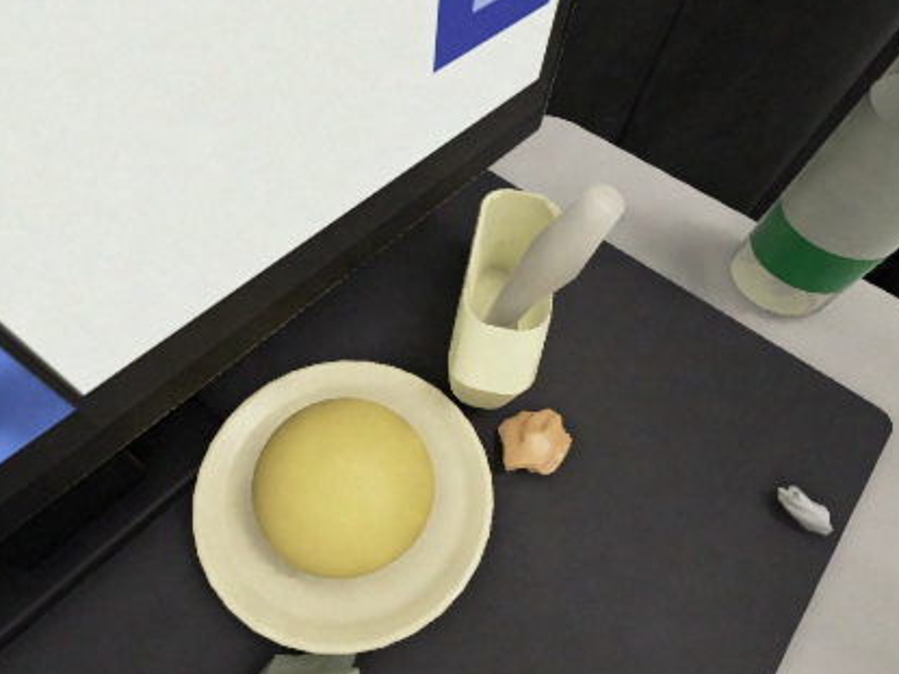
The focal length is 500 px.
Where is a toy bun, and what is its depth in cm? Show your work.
Position in the image: (315, 506)
Edge pixels: (277, 554), (409, 422)
Span in the image = √((409 - 277)² + (554 - 422)²) = 187 px
Physical span ≈ 7.1 cm
Depth = focal length × physical span / span in the image = 500 × 7.1 / 187 = 19.0 cm
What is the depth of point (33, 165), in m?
0.096
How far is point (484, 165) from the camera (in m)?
0.235
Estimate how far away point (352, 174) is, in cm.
16.8
